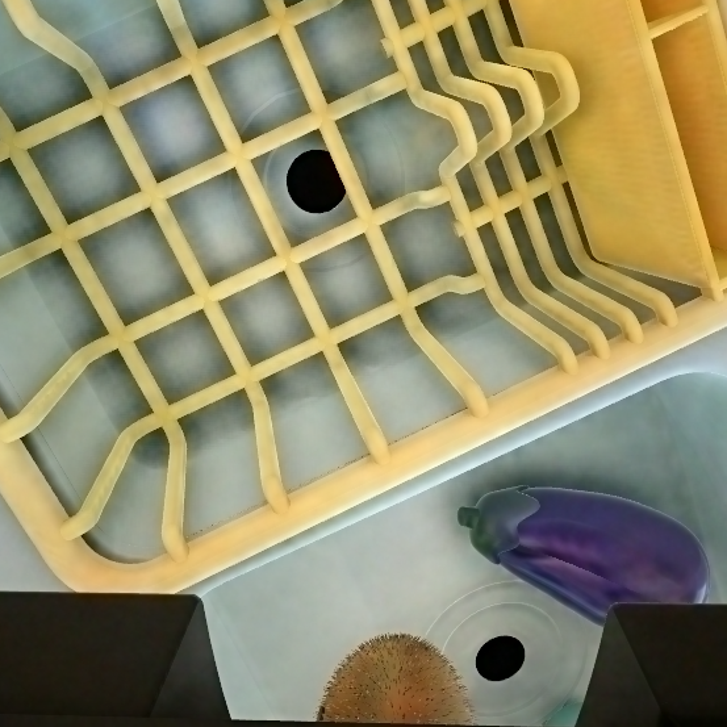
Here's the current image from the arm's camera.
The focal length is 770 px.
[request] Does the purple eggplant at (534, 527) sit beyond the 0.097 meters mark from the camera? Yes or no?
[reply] Yes.
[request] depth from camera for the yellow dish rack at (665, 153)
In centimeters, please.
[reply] The camera sees the yellow dish rack at (665, 153) at a depth of 16.3 centimeters.
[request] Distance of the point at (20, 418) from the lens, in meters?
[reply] Looking through the camera, the point at (20, 418) is about 0.155 meters away.
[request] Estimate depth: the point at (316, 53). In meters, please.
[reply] From the lens, the point at (316, 53) is about 0.202 meters away.
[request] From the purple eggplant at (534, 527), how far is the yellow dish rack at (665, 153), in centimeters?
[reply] The distance of the purple eggplant at (534, 527) from the yellow dish rack at (665, 153) is about 11.2 centimeters.
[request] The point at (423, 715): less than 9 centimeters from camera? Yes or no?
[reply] No.
